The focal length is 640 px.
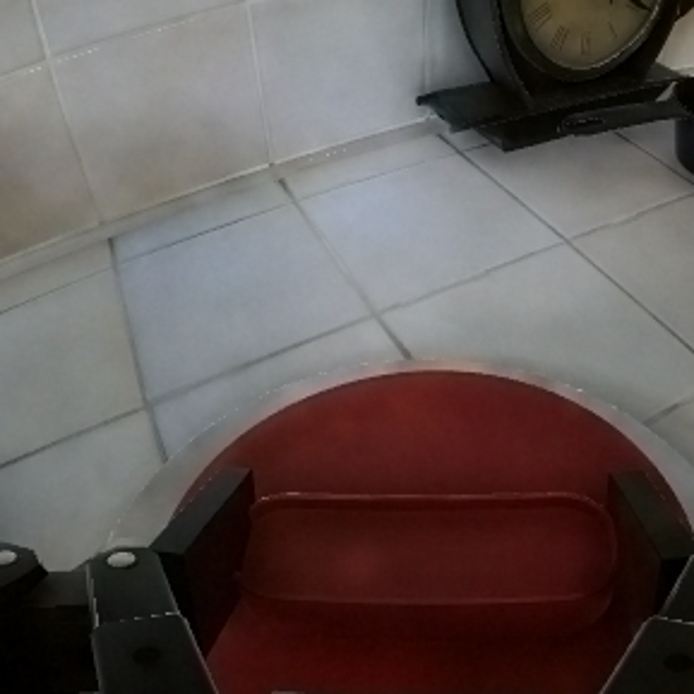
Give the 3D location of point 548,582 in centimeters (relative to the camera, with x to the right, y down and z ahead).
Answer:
(3.6, 4.5, 11.1)

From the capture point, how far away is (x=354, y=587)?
0.380 ft

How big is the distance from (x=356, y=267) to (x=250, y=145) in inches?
4.61

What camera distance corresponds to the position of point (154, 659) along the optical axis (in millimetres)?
61

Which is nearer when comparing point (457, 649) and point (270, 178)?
point (457, 649)

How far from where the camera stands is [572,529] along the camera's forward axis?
11.8cm

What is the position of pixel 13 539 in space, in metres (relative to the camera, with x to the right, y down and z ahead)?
(-0.136, 0.077, 0.230)

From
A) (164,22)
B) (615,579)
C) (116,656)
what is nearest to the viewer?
(116,656)

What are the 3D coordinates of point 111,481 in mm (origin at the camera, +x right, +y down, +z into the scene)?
(-96, 54, 246)

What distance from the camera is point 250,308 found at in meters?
0.308

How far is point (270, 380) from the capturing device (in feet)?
0.900

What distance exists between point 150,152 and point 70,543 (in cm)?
22.2

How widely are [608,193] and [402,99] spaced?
0.146 metres

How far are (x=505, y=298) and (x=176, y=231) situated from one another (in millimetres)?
191

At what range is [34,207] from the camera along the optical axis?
341 mm

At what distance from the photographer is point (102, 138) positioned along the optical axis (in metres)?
0.332

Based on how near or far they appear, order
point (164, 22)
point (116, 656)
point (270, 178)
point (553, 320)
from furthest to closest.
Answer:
point (270, 178), point (164, 22), point (553, 320), point (116, 656)

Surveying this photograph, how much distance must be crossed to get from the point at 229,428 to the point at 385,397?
0.083 m

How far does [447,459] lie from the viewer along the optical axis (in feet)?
0.489

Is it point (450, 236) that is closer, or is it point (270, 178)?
point (450, 236)

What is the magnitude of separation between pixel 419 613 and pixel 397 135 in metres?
0.355

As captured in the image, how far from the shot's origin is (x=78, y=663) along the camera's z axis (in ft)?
0.277

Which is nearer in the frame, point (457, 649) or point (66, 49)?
point (457, 649)
